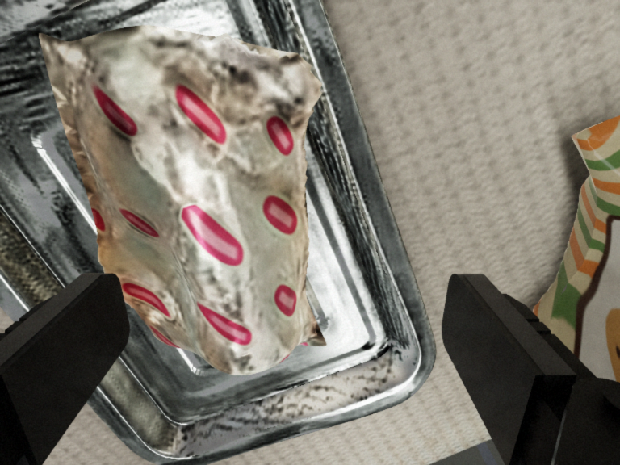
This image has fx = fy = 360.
Prompt: Distance between the wrapped snack at (202, 161) and the spot at (307, 416) please
Response: 161 mm

Prompt: Distance between the spot at (322, 203) and the spot at (581, 258) please
Response: 133 mm

Prompt: Distance between the spot at (158, 410) and the spot at (178, 236) please
Response: 150 mm

Prompt: Distance between the spot at (19, 23) and the spot at (479, 362) please
Response: 195 mm

Prompt: how far away is the wrapped snack at (202, 161) from the camera in this shot
Response: 126 mm

Prompt: How far away does the spot at (307, 416) sit from the point where this was shot?
Response: 211 mm

Prompt: The spot at (19, 23) is how far from the camera?
Response: 141 mm

